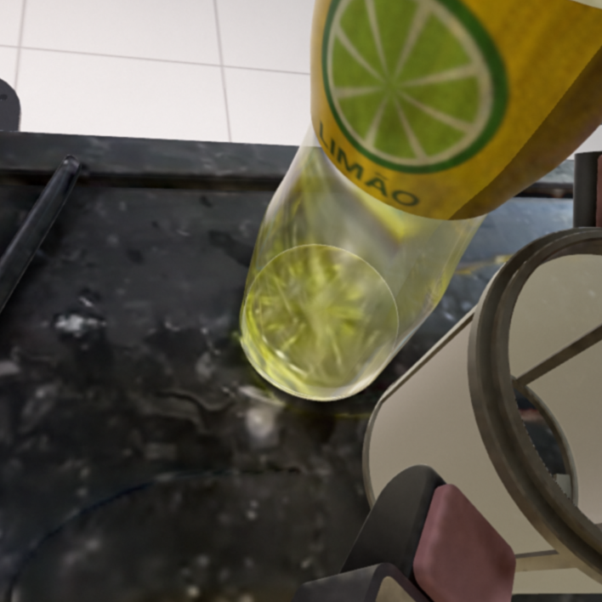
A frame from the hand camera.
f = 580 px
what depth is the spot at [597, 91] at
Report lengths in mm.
86 mm

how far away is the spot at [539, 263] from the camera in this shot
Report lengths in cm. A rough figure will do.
12 cm

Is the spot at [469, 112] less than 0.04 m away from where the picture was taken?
no

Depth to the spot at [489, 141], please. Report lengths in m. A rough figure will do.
0.10 m

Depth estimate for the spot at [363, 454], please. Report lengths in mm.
185 mm

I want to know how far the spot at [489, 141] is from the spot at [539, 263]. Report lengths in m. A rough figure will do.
0.04 m

